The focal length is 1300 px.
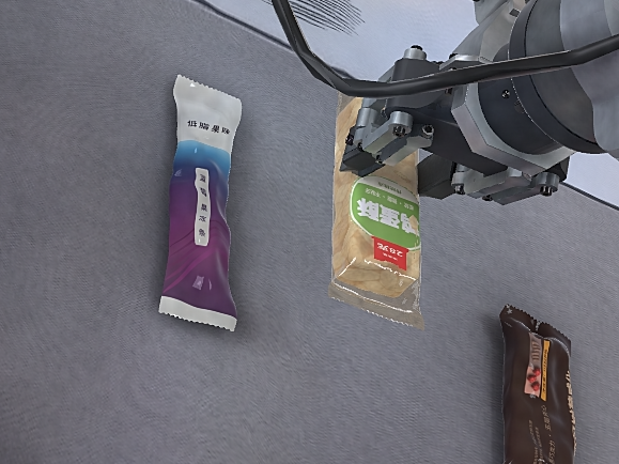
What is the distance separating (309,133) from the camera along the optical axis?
0.772 m

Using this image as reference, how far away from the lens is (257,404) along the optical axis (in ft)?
2.096

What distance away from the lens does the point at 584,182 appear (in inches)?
34.80

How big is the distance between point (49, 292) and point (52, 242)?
1.19 inches

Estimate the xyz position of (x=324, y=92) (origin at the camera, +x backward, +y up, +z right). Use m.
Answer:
(-0.796, 0.085, 0.009)

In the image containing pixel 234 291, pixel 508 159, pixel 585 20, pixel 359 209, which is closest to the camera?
pixel 585 20

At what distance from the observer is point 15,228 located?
2.036 feet

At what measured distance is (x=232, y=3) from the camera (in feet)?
2.596

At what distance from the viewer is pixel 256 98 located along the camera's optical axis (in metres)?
0.765

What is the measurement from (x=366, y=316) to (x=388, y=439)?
75 millimetres

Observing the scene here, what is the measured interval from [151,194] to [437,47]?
0.285 metres

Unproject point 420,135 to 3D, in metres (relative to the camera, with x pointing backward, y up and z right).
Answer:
(-0.558, 0.042, 0.048)

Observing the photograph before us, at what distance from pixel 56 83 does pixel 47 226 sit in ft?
0.307

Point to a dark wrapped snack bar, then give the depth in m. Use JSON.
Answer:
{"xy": [525, 391], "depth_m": 0.713}

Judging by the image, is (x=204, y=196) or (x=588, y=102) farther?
(x=204, y=196)

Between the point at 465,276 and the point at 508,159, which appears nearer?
the point at 508,159

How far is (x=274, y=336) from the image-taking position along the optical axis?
66.9 cm

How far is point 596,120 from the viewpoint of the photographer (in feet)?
1.488
